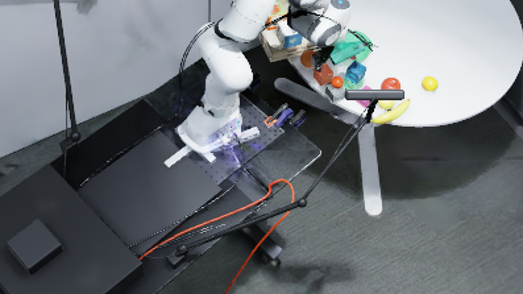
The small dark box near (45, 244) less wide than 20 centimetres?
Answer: Yes.
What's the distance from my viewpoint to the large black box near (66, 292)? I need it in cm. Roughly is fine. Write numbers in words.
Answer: Two hundred sixteen centimetres.
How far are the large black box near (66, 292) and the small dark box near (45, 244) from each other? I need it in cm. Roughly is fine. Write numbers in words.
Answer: Fifteen centimetres.
